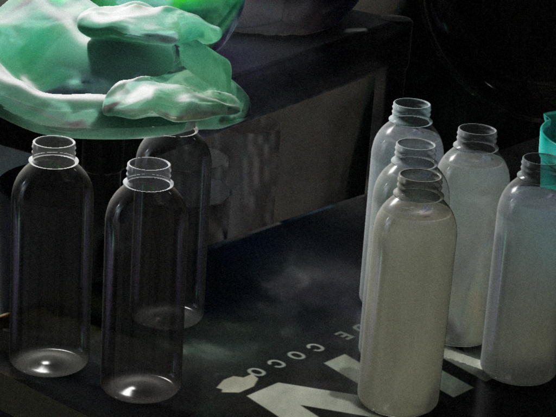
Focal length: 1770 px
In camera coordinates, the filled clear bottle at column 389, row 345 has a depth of 1.44 meters.
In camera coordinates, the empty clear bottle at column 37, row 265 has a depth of 1.46 meters.
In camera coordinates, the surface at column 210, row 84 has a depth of 1.60 meters.
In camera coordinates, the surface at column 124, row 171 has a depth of 1.91 meters.
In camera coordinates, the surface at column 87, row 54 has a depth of 1.66 meters.
